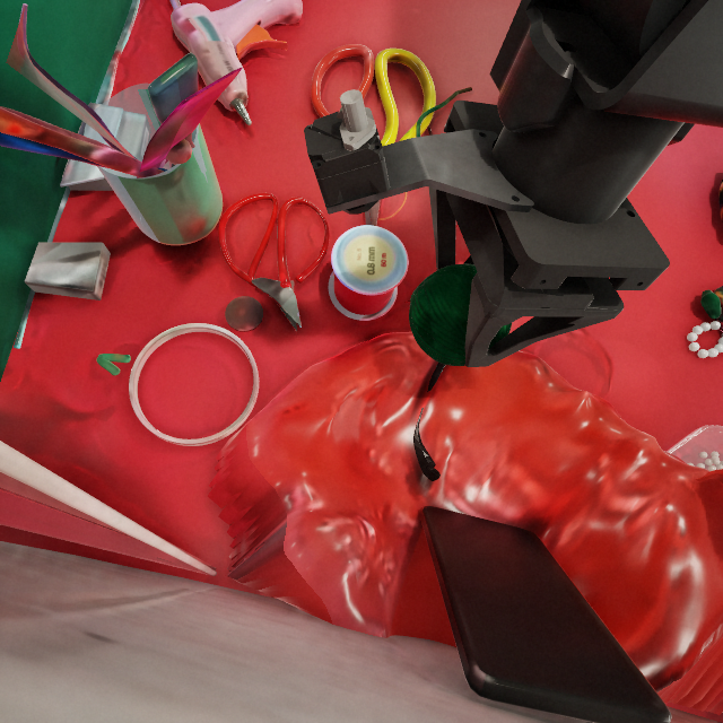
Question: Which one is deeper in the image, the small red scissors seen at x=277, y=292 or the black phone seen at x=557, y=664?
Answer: It would be the small red scissors.

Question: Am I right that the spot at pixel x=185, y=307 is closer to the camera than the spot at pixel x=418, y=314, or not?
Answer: No.

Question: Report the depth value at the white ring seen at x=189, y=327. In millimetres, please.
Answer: Maybe 371 millimetres.

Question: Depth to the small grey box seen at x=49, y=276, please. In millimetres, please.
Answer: 365 millimetres or so.

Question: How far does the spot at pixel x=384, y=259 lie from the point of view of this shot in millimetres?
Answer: 360 millimetres or so.

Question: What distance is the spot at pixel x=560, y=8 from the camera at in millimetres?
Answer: 198 millimetres, roughly.

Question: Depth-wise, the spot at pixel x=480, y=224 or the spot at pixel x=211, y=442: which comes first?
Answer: The spot at pixel x=480, y=224 is the nearer one.

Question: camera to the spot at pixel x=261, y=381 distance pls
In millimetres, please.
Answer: 373 millimetres or so.

